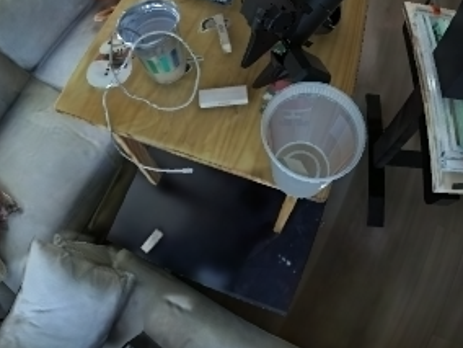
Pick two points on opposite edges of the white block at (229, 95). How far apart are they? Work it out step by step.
Actual span ≈ 7.6 cm
Edge pixels: (199, 98), (247, 94)
Apparent span = √((247 − 199)² + (98 − 94)²) = 48 px
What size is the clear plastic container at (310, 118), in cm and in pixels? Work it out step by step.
Actual span ≈ 12.0 cm
Edge pixels: (300, 81), (328, 184)
Apparent span = √((328 − 300)² + (184 − 81)²) = 107 px
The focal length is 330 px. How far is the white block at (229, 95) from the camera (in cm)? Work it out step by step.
Depth = focal length × actual span / apparent span = 330 × 7.6 / 48 = 52.2 cm
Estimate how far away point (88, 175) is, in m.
1.101
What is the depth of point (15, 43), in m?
1.232
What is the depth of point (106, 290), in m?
0.916
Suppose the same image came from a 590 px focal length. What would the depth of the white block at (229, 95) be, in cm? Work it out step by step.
Depth = focal length × actual span / apparent span = 590 × 7.6 / 48 = 93.4 cm
